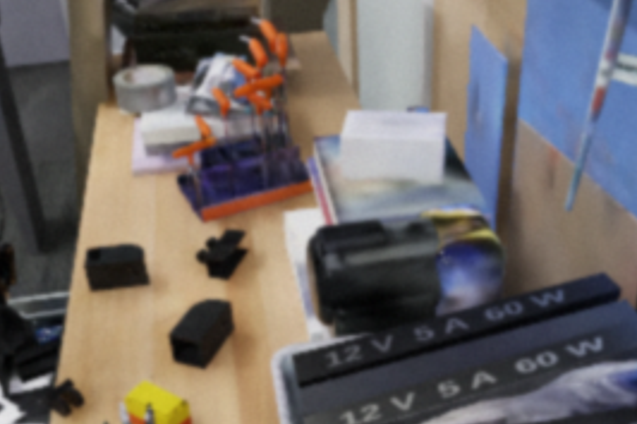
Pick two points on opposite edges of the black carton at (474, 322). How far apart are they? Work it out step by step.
Physical size ≈ 31.2 cm
Endpoints: (294, 372), (617, 283)
Size in pixels = √((617 − 294)² + (372 − 283)²) = 335 px
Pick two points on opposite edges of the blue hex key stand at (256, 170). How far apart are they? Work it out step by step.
Physical size ≈ 20.2 cm
Endpoints: (182, 192), (301, 158)
Size in pixels = √((301 − 182)² + (192 − 158)²) = 124 px
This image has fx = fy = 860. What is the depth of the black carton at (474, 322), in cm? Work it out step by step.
Depth = focal length × physical size ÷ size in pixels = 860 × 31.2 ÷ 335 = 80.1 cm
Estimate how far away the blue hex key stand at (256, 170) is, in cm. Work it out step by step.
Depth = focal length × physical size ÷ size in pixels = 860 × 20.2 ÷ 124 = 140.1 cm
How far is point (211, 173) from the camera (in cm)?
131.3
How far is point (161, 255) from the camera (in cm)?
124.8
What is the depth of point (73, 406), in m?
0.995
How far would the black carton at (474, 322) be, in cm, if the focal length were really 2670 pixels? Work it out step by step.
Depth = focal length × physical size ÷ size in pixels = 2670 × 31.2 ÷ 335 = 248.7 cm
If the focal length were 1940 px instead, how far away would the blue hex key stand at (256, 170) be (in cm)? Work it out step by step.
Depth = focal length × physical size ÷ size in pixels = 1940 × 20.2 ÷ 124 = 316.0 cm
